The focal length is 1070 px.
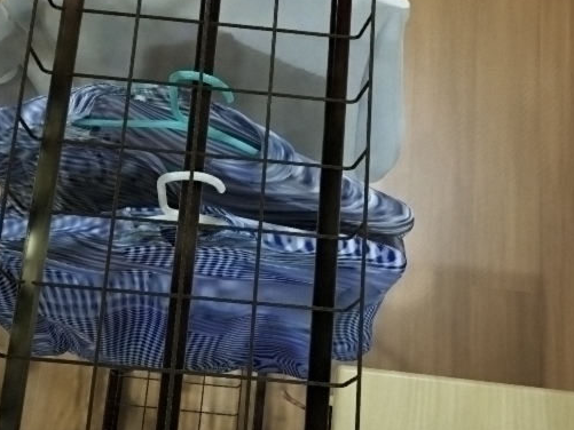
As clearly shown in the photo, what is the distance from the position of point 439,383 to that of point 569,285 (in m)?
0.693

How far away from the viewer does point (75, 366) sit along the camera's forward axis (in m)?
2.226

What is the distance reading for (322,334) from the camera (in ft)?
2.472

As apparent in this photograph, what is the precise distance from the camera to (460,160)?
246.5 cm

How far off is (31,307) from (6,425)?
0.083 meters

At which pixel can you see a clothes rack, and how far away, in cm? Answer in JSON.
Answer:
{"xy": [316, 367], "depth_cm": 74.6}

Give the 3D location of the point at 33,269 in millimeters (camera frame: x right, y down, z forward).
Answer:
(-179, 38, 748)

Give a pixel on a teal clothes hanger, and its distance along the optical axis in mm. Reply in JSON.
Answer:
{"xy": [182, 124], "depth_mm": 966}

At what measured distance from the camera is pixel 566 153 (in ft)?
8.194

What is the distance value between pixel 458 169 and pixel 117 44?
136.7cm

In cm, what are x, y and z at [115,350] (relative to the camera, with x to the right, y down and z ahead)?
(-22.8, 18.0, 140.8)

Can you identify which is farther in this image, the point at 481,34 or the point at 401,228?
the point at 481,34

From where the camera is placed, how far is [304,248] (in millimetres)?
983

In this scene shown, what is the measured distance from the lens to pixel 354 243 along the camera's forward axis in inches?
39.96

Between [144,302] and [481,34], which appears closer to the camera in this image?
[144,302]

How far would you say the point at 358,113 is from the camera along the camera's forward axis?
134.0cm

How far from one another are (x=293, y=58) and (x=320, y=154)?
10.32 inches

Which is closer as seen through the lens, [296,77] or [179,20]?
[179,20]

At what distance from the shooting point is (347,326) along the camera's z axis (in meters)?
1.255
